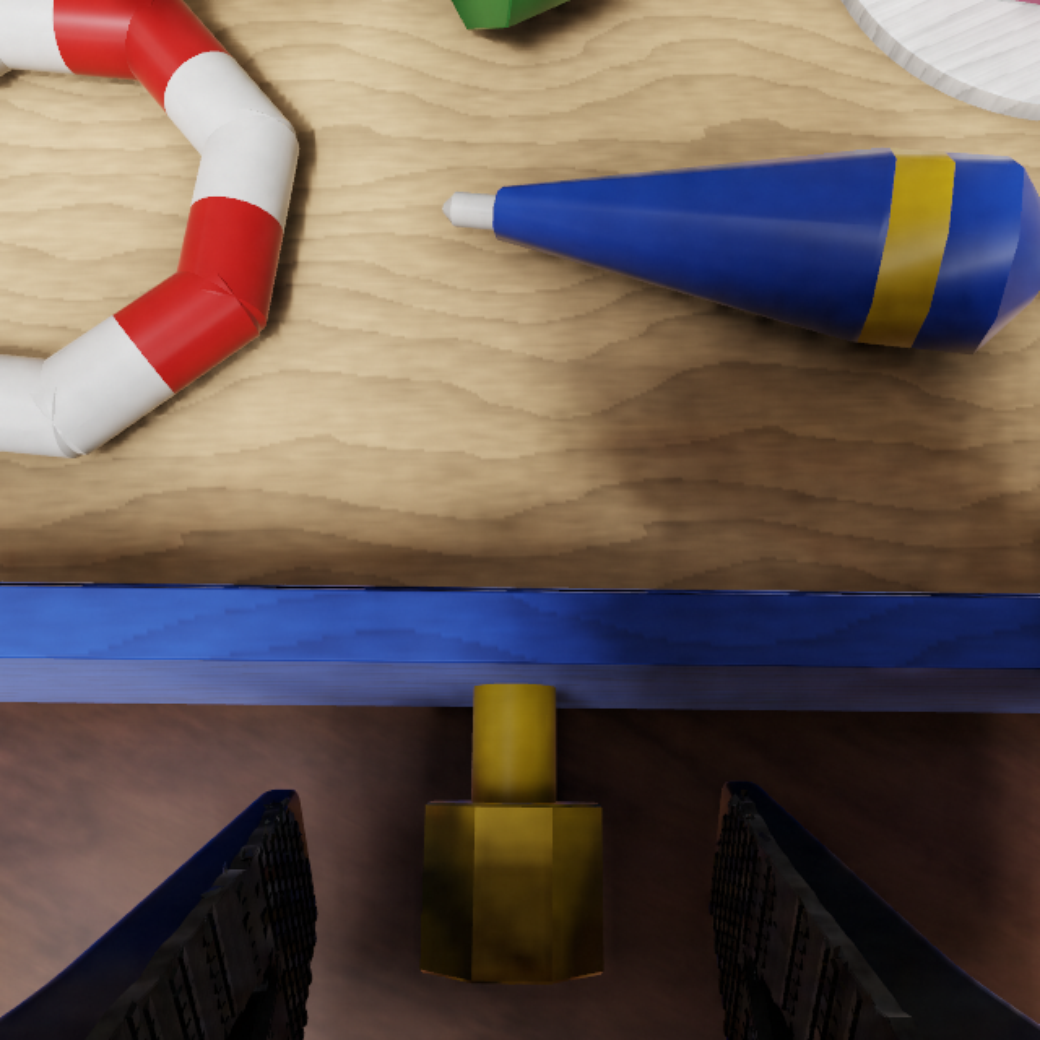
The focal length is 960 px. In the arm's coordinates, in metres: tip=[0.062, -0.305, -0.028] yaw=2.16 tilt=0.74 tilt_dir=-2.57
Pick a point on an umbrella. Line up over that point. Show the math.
Umbrella: pixel (860, 234)
Spot straight below the gripper: (511, 824)
Error right in the picture ~ 0.044 m
Error up in the picture ~ 0.070 m
Picture right, in the arm's axes = (cos(yaw), sin(yaw)) = (cos(2.16), sin(2.16)) = (-0.556, 0.831)
Picture up, in the arm's axes = (-sin(yaw), cos(yaw)) = (-0.831, -0.556)
Move = error right * picture right + error up * picture up = 0.044 * (-0.556, 0.831) + 0.070 * (-0.831, -0.556) = (-0.083, -0.002) m
New position = tip + move = (0.062, -0.305) + (-0.083, -0.002) = (-0.021, -0.307) m
Length of the move = sqrt((-0.083)**2 + (-0.002)**2) = 0.083 m
Lined up before moving (within 0.02 m)? 0.083 >= 0.02, so no
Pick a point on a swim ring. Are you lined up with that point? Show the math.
Swim ring: pixel (38, 411)
Spot straight below the gripper: (511, 824)
Error right in the picture ~ -0.060 m
Error up in the picture ~ 0.051 m
Picture right, in the arm's axes = (cos(yaw), sin(yaw)) = (cos(2.16), sin(2.16)) = (-0.556, 0.831)
Picture up, in the arm's axes = (-sin(yaw), cos(yaw)) = (-0.831, -0.556)
Move = error right * picture right + error up * picture up = -0.060 * (-0.556, 0.831) + 0.051 * (-0.831, -0.556) = (-0.009, -0.078) m
New position = tip + move = (0.062, -0.305) + (-0.009, -0.078) = (0.053, -0.383) m
Length of the move = sqrt((-0.009)**2 + (-0.078)**2) = 0.079 m
Lined up (within 0.02 m)? 0.079 >= 0.02, so no
